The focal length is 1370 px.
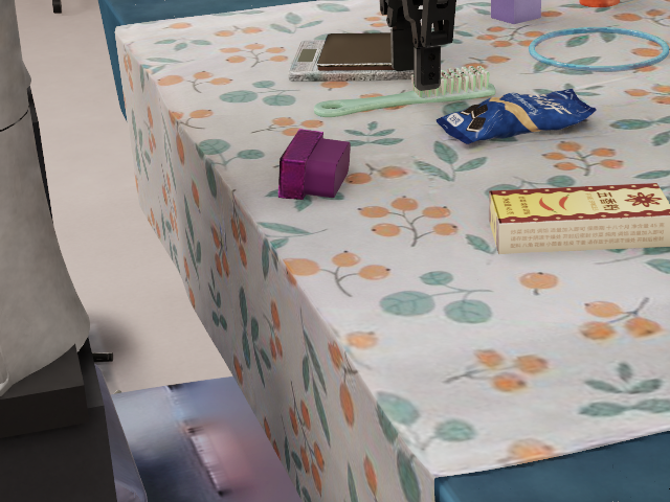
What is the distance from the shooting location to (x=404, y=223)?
967 mm

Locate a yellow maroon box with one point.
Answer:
(529, 230)

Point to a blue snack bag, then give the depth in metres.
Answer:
[484, 118], 1.099 metres

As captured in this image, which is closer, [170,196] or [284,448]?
[284,448]

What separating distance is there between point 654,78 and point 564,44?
0.431 ft

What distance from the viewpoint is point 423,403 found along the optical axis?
29.48 inches

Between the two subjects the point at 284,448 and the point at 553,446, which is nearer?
the point at 553,446

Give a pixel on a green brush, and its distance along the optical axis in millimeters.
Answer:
(468, 86), 1208 millimeters

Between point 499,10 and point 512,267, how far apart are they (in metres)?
0.583

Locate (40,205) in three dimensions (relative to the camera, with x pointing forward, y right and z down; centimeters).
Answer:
(76.1, -16.4, -2.5)

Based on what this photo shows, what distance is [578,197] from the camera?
938 millimetres

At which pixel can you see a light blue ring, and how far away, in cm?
(632, 31), 134.3 cm

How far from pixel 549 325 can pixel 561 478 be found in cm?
15.6

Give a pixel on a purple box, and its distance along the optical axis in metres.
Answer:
[327,163], 1.002 metres

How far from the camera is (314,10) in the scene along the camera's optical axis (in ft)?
4.882

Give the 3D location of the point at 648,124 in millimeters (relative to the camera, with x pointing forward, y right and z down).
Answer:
(1119, 257, -103)

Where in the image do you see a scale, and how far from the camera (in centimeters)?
[373,54], 127.5 centimeters

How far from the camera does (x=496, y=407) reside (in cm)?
74.2

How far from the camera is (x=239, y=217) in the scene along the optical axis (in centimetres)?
102.3

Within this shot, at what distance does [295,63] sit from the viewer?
1284 mm

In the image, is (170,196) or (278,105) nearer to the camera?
(278,105)

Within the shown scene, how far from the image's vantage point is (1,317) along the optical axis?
733mm

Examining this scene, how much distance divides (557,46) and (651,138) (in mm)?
259
